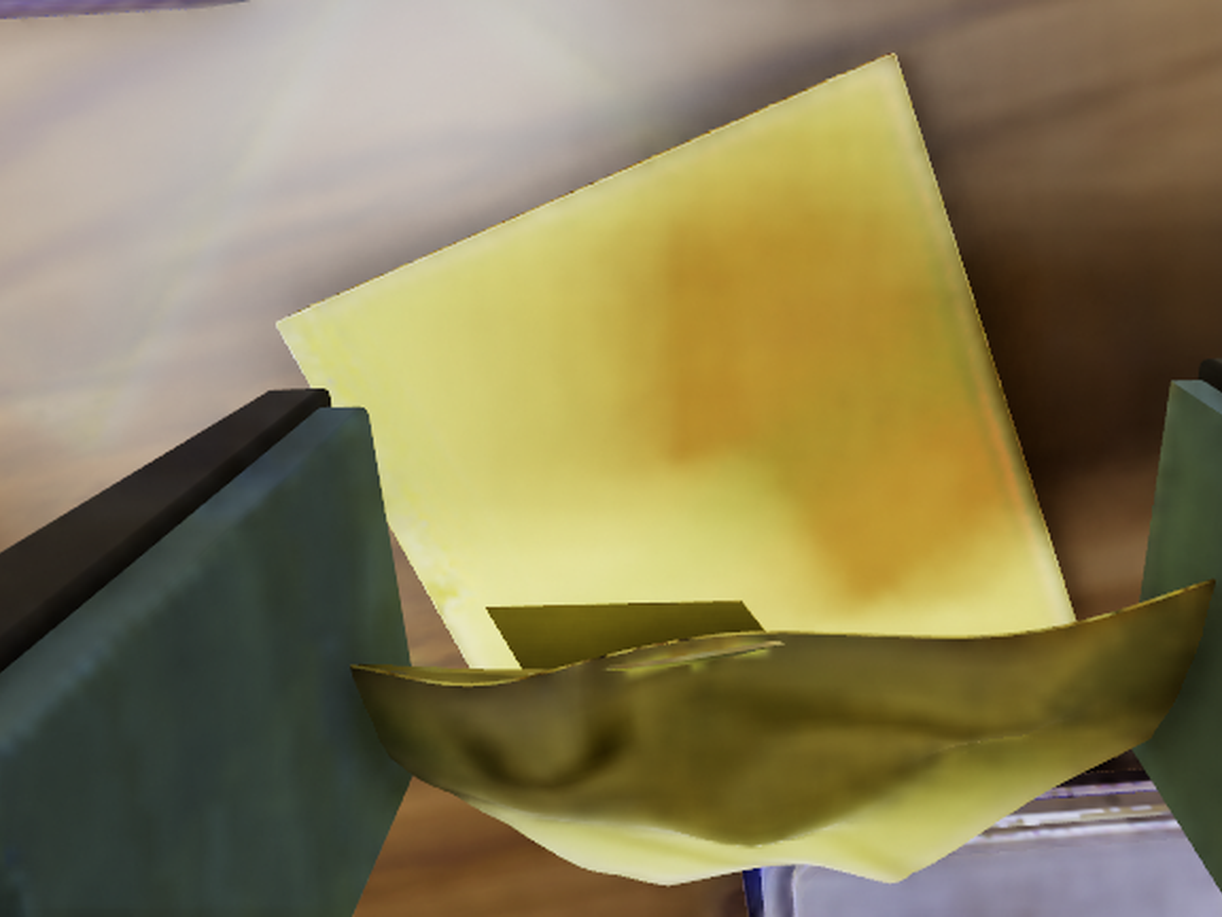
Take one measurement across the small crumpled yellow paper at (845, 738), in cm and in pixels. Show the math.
Physical span ~ 5.3 cm
Edges: (388, 755), (1158, 727)
Span in pixels = sqrt((1158 - 388)**2 + (755 - 727)**2) = 771 px
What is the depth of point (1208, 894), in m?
0.131
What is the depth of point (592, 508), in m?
0.121
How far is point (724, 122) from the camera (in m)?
0.111
